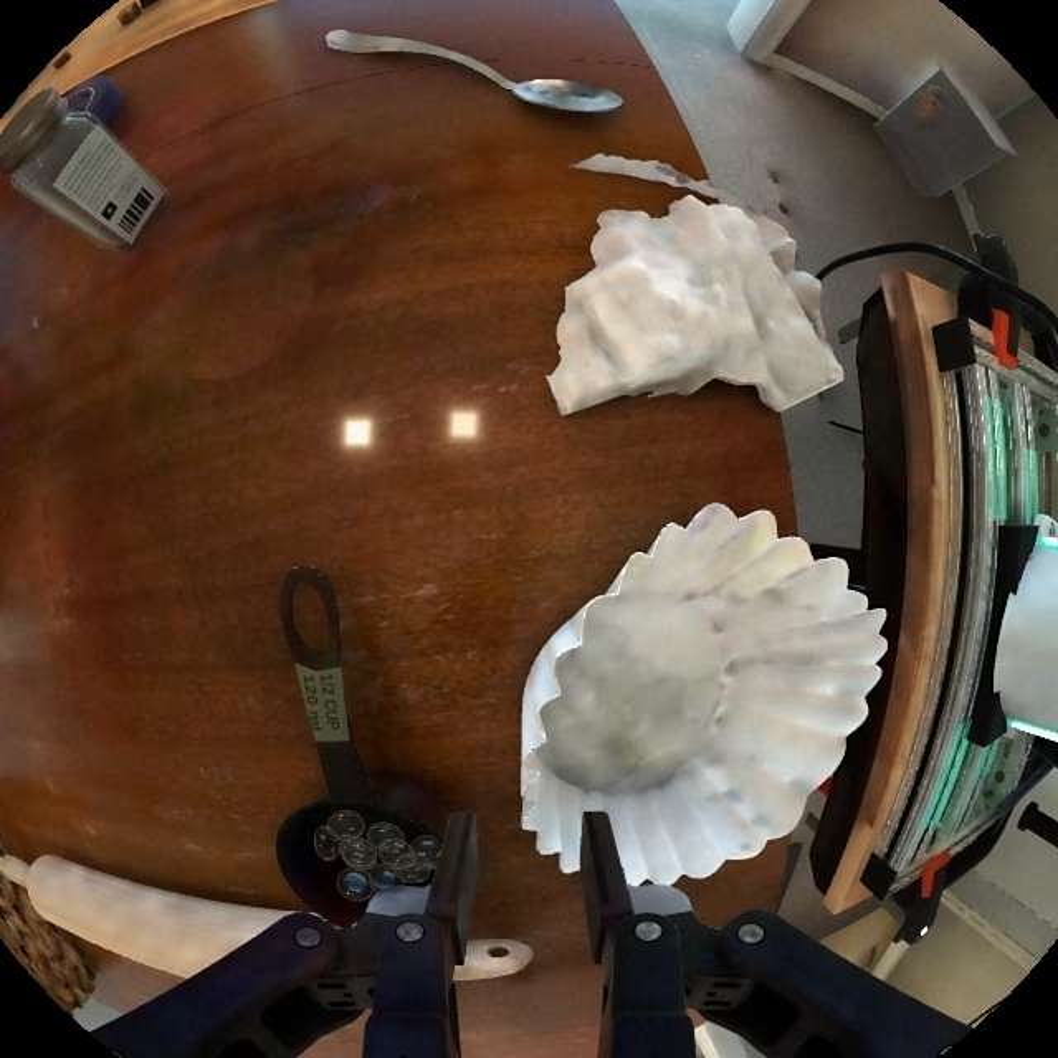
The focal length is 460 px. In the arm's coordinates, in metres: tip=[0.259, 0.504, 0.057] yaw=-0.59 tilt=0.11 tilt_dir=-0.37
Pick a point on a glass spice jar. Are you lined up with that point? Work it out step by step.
Glass spice jar: at (126, 195)
Going straight down, the gripper lands at: (509, 717)
Offset right in the image ≈ -0.200 m
Offset up in the image ≈ 0.251 m
Image right, in the arm's axes = (cos(yaw), sin(yaw)) = (cos(-0.59), sin(-0.59)) = (0.831, -0.556)
Image up, in the arm's axes = (-sin(yaw), cos(yaw)) = (0.556, 0.831)
Move = offset right × image right + offset up × image up = -0.200 × (0.831, -0.556) + 0.251 × (0.556, 0.831) = (-0.027, 0.320) m
Target = tip + move = (0.259, 0.504) + (-0.027, 0.320) = (0.232, 0.824) m
Distance to move = √((-0.027)² + 0.320²) = 0.321 m
Lined up (within 0.02 m)? 0.321 ≥ 0.02, so no
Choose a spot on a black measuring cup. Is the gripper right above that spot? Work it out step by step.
Black measuring cup: at (415, 807)
Going straight down, the gripper lands at: (509, 717)
Offset right in the image ≈ -0.039 m
Offset up in the image ≈ -0.028 m
Image right, in the arm's axes = (cos(yaw), sin(yaw)) = (cos(-0.59), sin(-0.59)) = (0.831, -0.556)
Image up, in the arm's axes = (-sin(yaw), cos(yaw)) = (0.556, 0.831)
Move = offset right × image right + offset up × image up = -0.039 × (0.831, -0.556) + (-0.028) × (0.556, 0.831) = (-0.048, -0.002) m
Target = tip + move = (0.259, 0.504) + (-0.048, -0.002) = (0.211, 0.502) m
Distance to move = √((-0.048)² + (-0.002)²) = 0.048 m
Lined up (within 0.02 m)? 0.048 ≥ 0.02, so no
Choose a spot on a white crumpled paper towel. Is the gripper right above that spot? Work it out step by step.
White crumpled paper towel: at (663, 290)
Going straight down, the gripper lands at: (509, 717)
Offset right in the image ≈ 0.058 m
Offset up in the image ≈ 0.175 m
Image right, in the arm's axes = (cos(yaw), sin(yaw)) = (cos(-0.59), sin(-0.59)) = (0.831, -0.556)
Image up, in the arm's axes = (-sin(yaw), cos(yaw)) = (0.556, 0.831)
Move = offset right × image right + offset up × image up = 0.058 × (0.831, -0.556) + 0.175 × (0.556, 0.831) = (0.145, 0.113) m
Target = tip + move = (0.259, 0.504) + (0.145, 0.113) = (0.404, 0.617) m
Distance to move = √(0.145² + 0.113²) = 0.184 m
Lined up (within 0.02 m)? 0.184 ≥ 0.02, so no
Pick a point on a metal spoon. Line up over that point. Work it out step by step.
Metal spoon: at (569, 96)
Going straight down, the gripper lands at: (509, 717)
Offset right in the image ≈ 0.029 m
Offset up in the image ≈ 0.314 m
Image right, in the arm's axes = (cos(yaw), sin(yaw)) = (cos(-0.59), sin(-0.59)) = (0.831, -0.556)
Image up, in the arm's axes = (-sin(yaw), cos(yaw)) = (0.556, 0.831)
Move = offset right × image right + offset up × image up = 0.029 × (0.831, -0.556) + 0.314 × (0.556, 0.831) = (0.199, 0.245) m
Target = tip + move = (0.259, 0.504) + (0.199, 0.245) = (0.458, 0.749) m
Distance to move = √(0.199² + 0.245²) = 0.316 m
Already lined up (within 0.02 m)? 0.316 ≥ 0.02, so no
